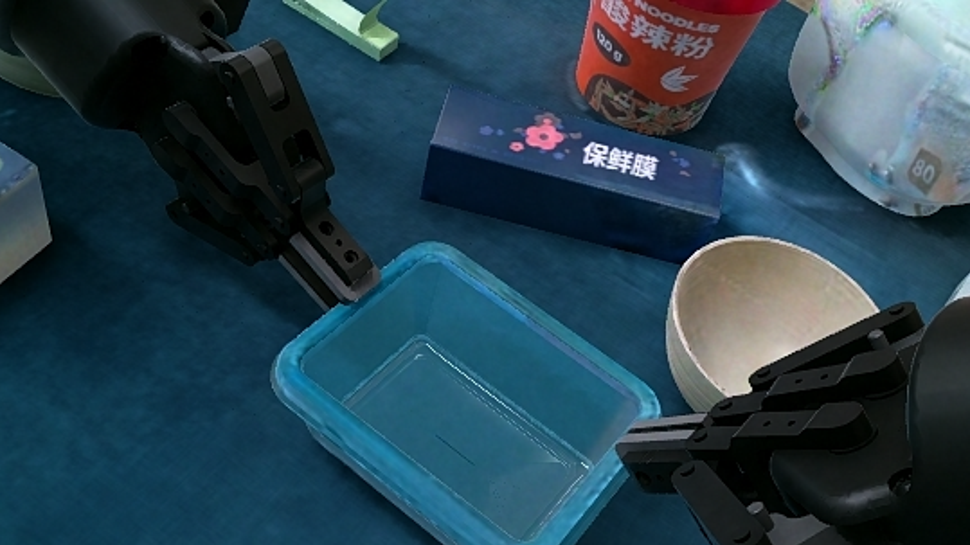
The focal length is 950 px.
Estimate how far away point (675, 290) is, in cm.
45.9
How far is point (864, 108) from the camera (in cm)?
58.6
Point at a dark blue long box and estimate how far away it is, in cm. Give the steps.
Position in the image: (652, 177)
Endpoints: (430, 140), (719, 214)
Size in pixels = sqrt((719 - 430)^2 + (214 - 140)^2) = 298 px
Actual size: about 16.1 cm
Depth = focal length * actual size / size in pixels = 950 * 16.1 / 298 = 51.3 cm
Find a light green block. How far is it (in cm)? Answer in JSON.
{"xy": [341, 13], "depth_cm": 59.2}
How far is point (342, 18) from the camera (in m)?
0.590
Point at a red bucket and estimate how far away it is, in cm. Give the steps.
Position in the image: (639, 62)
Endpoints: (579, 58), (724, 75)
Size in pixels = sqrt((724 - 579)^2 + (75 - 58)^2) = 146 px
Actual size: about 9.2 cm
Depth = focal length * actual size / size in pixels = 950 * 9.2 / 146 = 59.9 cm
